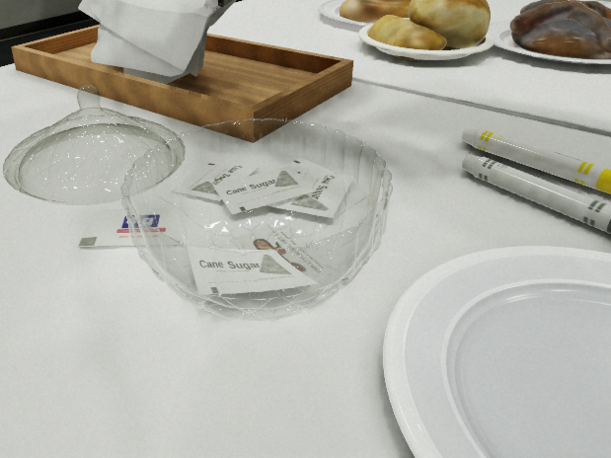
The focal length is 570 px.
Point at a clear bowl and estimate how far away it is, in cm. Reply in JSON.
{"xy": [187, 194], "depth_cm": 31.2}
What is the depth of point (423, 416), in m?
0.20
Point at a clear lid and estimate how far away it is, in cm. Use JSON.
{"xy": [89, 164], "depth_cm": 35.2}
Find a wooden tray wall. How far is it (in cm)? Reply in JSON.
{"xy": [190, 106], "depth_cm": 45.6}
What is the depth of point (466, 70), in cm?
57.4
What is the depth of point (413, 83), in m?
0.54
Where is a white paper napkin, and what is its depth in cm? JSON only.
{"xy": [162, 31], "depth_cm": 50.6}
